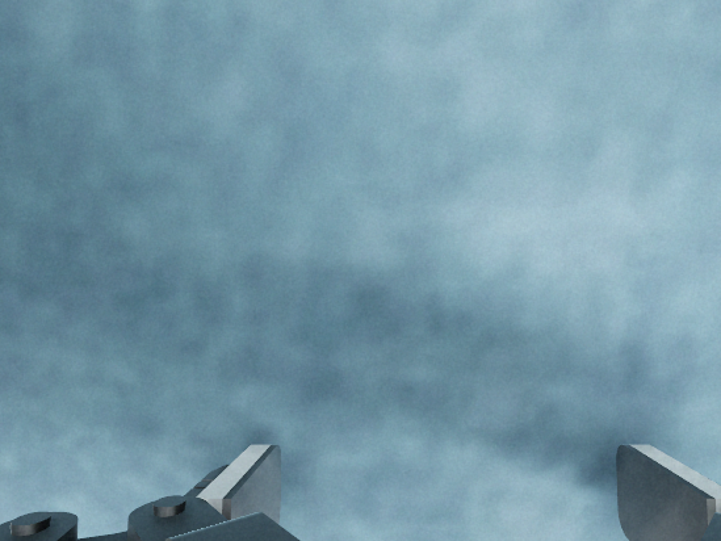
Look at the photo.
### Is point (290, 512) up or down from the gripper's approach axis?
Down

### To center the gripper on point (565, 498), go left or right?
Right

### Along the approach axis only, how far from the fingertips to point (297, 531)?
1.1 centimetres

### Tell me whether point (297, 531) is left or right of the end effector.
Left

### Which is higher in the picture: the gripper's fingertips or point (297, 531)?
The gripper's fingertips

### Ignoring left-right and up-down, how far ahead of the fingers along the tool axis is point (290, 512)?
0.9 centimetres

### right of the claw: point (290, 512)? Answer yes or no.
No

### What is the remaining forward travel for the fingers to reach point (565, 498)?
0.5 centimetres

